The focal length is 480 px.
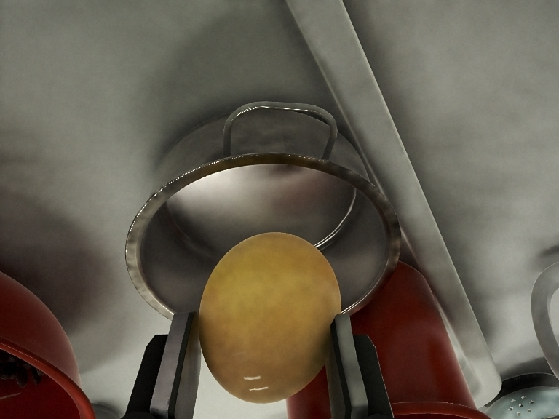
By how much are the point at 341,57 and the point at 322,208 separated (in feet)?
0.274

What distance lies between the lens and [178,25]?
15.2 centimetres

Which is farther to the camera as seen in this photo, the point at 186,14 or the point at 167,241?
the point at 167,241

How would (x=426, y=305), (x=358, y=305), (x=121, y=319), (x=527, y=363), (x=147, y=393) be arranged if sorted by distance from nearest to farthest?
1. (x=147, y=393)
2. (x=358, y=305)
3. (x=426, y=305)
4. (x=121, y=319)
5. (x=527, y=363)

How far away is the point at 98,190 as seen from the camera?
0.195m

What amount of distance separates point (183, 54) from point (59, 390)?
0.187 m

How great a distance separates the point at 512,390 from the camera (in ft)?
1.118

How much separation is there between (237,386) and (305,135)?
0.268ft

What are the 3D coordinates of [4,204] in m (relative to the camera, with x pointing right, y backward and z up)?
(-0.112, -0.196, 0.002)

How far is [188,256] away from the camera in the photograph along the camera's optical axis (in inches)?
8.42

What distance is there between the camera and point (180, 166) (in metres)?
0.158

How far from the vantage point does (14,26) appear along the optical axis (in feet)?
0.489

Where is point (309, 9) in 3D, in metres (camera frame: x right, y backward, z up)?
(0.008, -0.127, 0.053)

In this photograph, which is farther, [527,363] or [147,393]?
[527,363]

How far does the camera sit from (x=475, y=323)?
234 mm

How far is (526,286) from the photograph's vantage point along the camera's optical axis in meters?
0.270

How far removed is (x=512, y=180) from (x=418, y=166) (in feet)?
0.151
